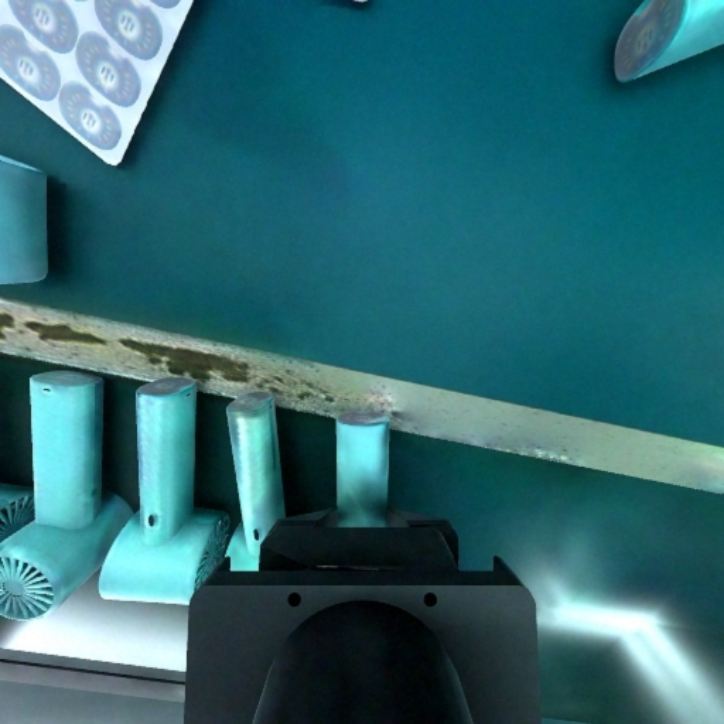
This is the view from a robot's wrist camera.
the beige worn rail at pixel (632, 457) → the point at (34, 137) length ... 40 centimetres
range to the handheld fan at pixel (371, 434) ... 14 centimetres
the handheld fan at pixel (371, 434) → the point at (62, 330) length ... 20 centimetres
depth to the point at (62, 330) ... 16 centimetres
the beige worn rail at pixel (632, 457) camera depth ... 18 centimetres
